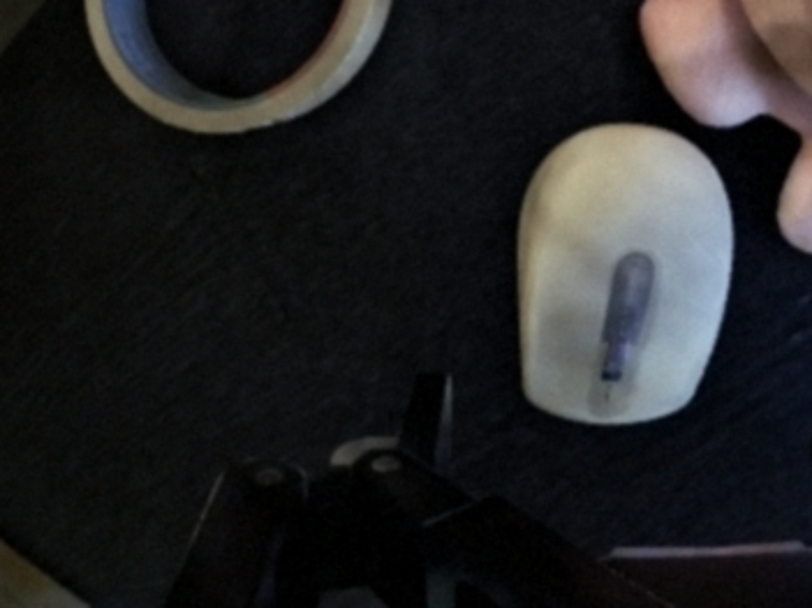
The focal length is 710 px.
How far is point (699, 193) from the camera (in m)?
0.186
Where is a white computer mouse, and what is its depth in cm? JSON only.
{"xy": [598, 301], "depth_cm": 19.0}
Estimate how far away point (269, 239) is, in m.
0.222
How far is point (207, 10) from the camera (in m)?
0.202
